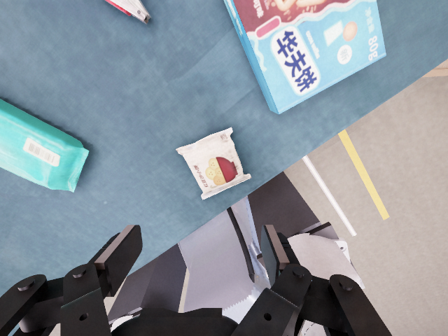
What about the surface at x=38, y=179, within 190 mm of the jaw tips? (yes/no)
no
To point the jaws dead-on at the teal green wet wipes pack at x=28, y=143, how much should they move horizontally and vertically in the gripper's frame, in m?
0.258 m to the left, then 0.045 m up
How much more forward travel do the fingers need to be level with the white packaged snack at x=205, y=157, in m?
~0.166 m
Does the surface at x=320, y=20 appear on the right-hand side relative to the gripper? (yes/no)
yes
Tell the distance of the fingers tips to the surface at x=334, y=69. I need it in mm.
~241 mm
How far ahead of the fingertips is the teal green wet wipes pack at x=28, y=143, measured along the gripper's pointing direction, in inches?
~5.5 in
